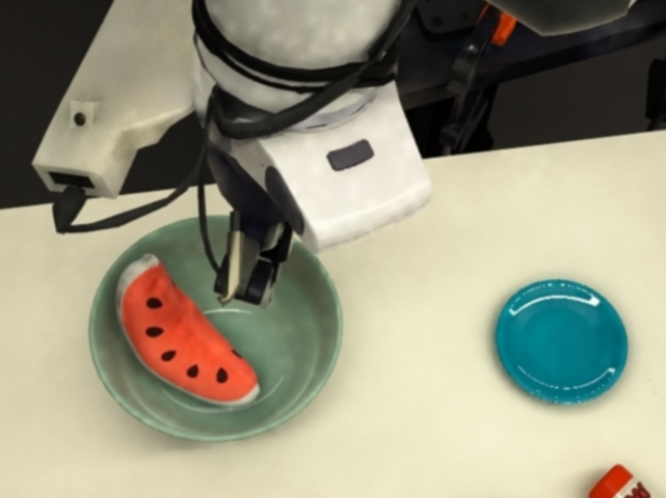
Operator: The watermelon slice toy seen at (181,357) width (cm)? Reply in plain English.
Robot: Best guess: 5.3 centimetres.
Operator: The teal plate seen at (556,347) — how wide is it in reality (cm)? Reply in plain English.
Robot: It measures about 9.9 centimetres.
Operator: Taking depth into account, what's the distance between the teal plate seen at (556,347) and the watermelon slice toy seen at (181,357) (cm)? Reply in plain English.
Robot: They're about 28.1 centimetres apart.
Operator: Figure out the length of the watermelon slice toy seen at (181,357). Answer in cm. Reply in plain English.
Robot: I'd put the watermelon slice toy seen at (181,357) at 12.3 centimetres.
